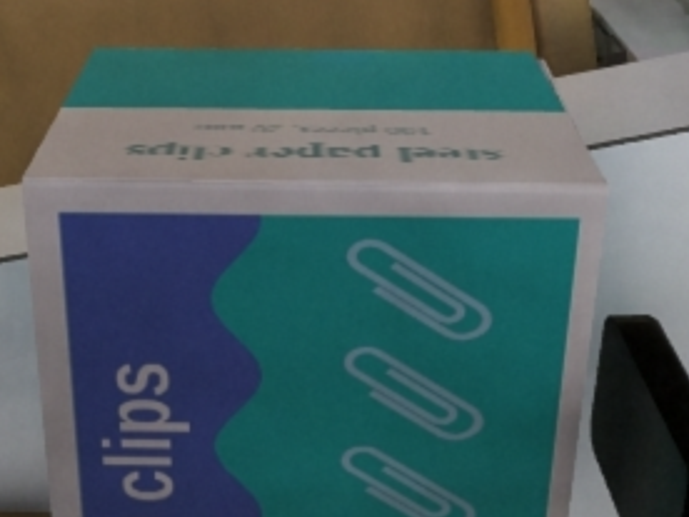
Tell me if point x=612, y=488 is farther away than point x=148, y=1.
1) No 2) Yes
1

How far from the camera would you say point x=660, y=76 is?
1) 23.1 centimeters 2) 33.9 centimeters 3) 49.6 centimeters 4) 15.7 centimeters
1

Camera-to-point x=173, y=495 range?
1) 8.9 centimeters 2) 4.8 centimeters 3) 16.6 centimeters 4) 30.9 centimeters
3

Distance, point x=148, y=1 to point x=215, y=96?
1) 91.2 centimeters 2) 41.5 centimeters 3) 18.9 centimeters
3

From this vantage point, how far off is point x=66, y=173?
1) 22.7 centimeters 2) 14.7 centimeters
2

